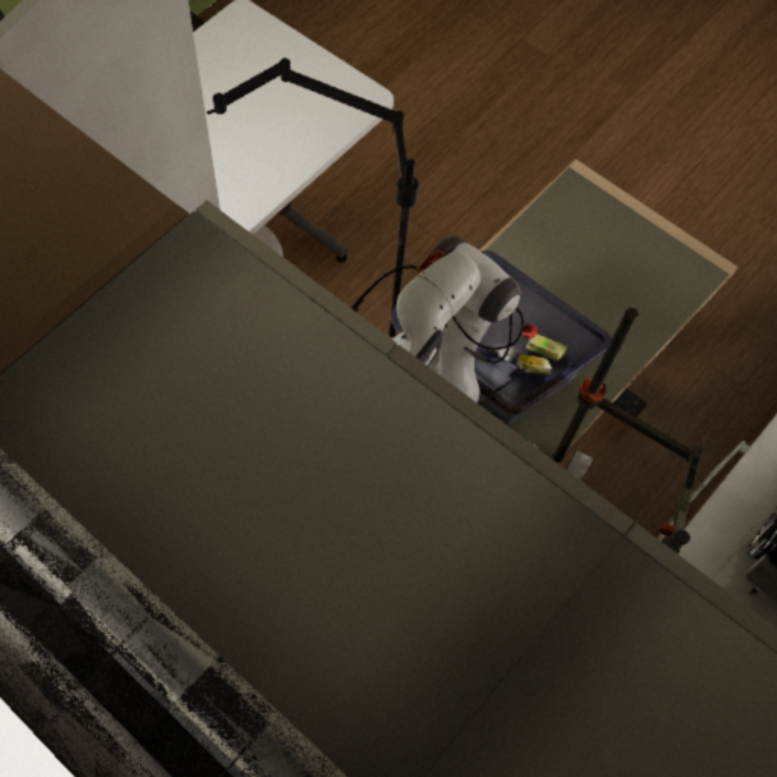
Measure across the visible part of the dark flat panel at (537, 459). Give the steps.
Physical span ≈ 29.5 cm
Edges: (392, 349), (627, 528)
Span in the image = √((627 - 392)² + (528 - 349)²) = 295 px
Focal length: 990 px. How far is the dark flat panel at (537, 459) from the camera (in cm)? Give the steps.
Depth = focal length · physical span / span in the image = 990 · 29.5 / 295 = 99.0 cm
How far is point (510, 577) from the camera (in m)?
0.928
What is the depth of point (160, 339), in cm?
104.8
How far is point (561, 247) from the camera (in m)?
2.973
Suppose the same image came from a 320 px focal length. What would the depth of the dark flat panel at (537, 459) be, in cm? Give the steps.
Depth = focal length · physical span / span in the image = 320 · 29.5 / 295 = 32.0 cm
